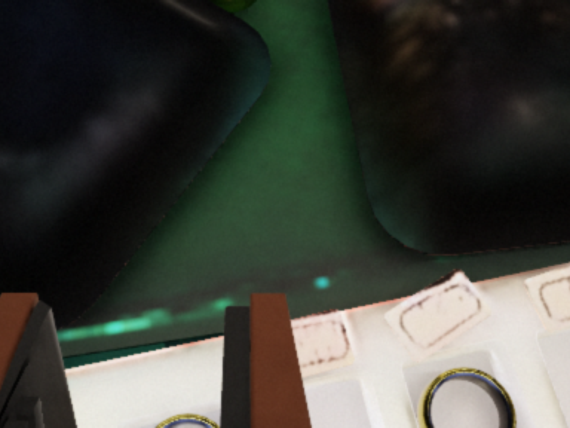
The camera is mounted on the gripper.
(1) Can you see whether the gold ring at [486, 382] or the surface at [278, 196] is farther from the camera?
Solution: The surface at [278, 196].
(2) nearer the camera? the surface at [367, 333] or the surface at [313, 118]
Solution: The surface at [367, 333].
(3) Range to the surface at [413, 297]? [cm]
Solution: Around 18 centimetres.
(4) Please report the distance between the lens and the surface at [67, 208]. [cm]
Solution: Around 18 centimetres.
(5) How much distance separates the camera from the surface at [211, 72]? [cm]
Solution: Around 21 centimetres.
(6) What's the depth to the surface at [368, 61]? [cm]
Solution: Around 22 centimetres.
